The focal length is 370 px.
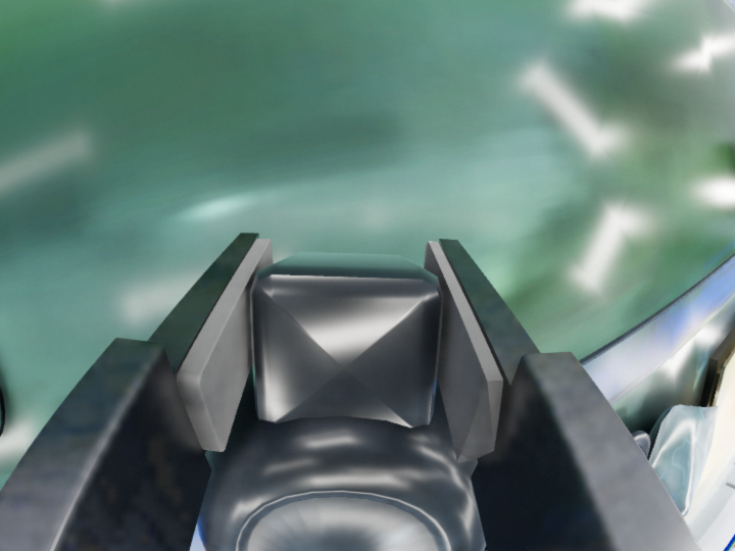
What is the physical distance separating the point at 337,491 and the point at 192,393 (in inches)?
1.20

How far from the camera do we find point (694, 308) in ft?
0.80

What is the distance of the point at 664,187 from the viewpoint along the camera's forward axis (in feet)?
0.71

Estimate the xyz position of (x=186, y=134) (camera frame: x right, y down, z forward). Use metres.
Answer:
(-0.070, -0.055, 0.125)

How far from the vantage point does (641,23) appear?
0.20 m

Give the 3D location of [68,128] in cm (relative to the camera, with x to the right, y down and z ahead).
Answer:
(-12.2, -6.0, 10.8)

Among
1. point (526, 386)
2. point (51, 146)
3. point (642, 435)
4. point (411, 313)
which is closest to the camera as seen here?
point (526, 386)

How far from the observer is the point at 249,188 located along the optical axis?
0.14m

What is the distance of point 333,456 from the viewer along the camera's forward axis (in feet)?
0.17

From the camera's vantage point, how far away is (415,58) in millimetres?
148

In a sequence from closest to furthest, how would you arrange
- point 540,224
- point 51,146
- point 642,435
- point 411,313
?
1. point 411,313
2. point 51,146
3. point 540,224
4. point 642,435

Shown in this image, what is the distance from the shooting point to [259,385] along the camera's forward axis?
57 millimetres

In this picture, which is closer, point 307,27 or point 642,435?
point 307,27

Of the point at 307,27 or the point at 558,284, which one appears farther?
the point at 558,284

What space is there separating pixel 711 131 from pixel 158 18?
18.36 inches

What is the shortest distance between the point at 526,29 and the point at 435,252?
0.18m

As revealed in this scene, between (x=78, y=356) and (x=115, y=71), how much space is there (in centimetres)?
12.0

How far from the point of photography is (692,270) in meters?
0.24

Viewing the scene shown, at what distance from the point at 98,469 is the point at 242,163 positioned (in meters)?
0.13

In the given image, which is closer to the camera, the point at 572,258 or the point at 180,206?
the point at 180,206

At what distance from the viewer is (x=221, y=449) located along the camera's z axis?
0.04 metres

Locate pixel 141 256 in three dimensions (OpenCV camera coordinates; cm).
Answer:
(-8.8, -0.7, 12.5)
